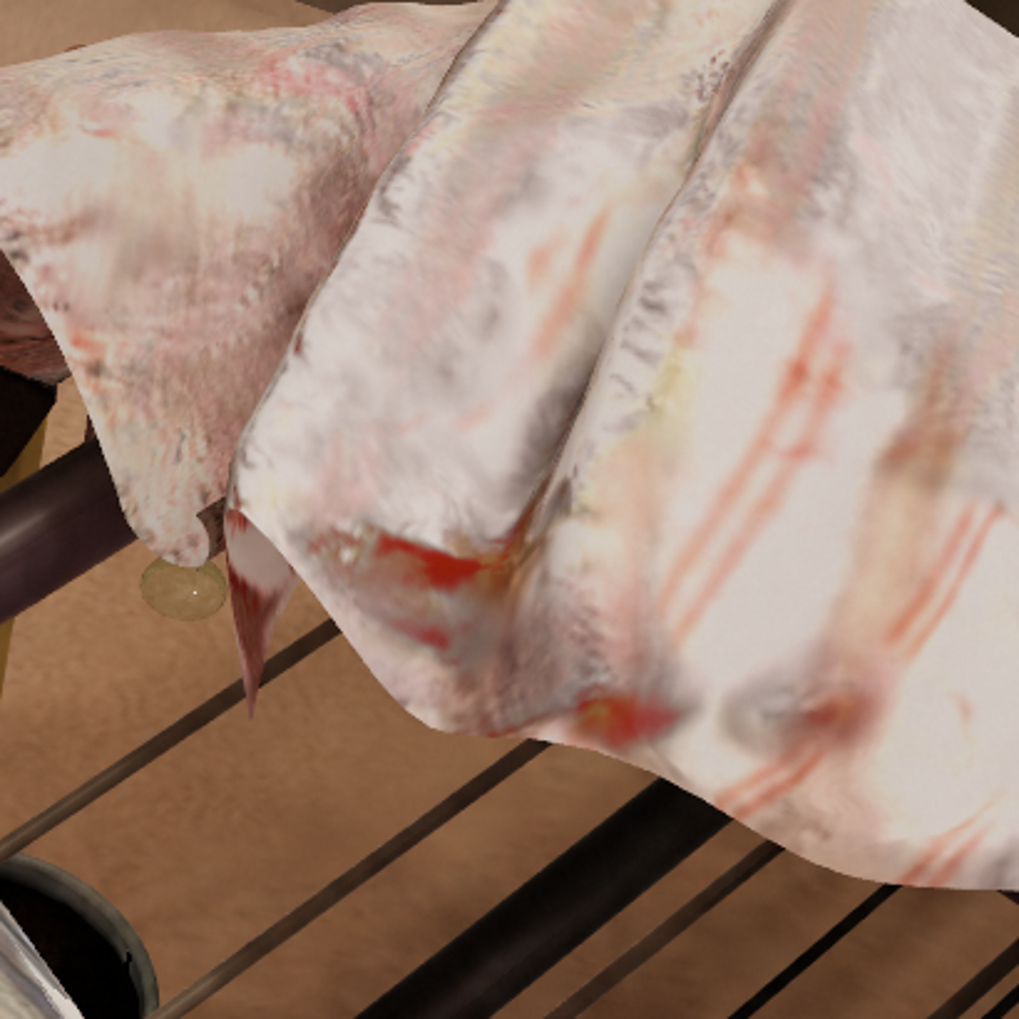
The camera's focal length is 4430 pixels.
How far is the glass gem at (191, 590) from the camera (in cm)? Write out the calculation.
True span: about 1.9 cm
Opposite edges: (141, 586), (225, 594)
Apparent span = sqrt((225 - 141)^2 + (594 - 586)^2) = 84 px
Depth = focal length * true span / apparent span = 4430 * 1.9 / 84 = 100.2 cm
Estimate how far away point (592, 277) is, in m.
0.50
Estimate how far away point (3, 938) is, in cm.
42.9
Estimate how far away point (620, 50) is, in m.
0.53
